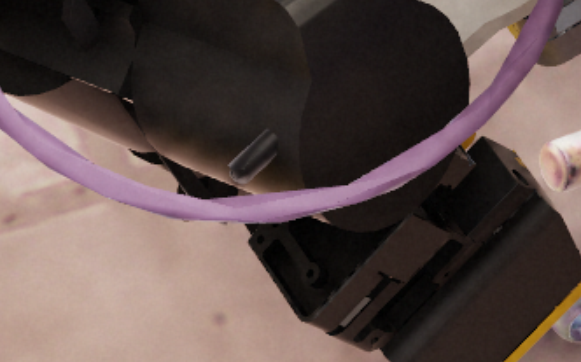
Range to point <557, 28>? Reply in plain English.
The depth is 1164 mm.
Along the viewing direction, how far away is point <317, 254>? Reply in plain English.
About 1174 mm.
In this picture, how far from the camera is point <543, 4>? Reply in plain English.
That's 1060 mm.
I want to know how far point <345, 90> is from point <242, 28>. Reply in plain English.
~28 mm
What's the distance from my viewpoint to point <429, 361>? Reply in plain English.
That's 1194 mm.
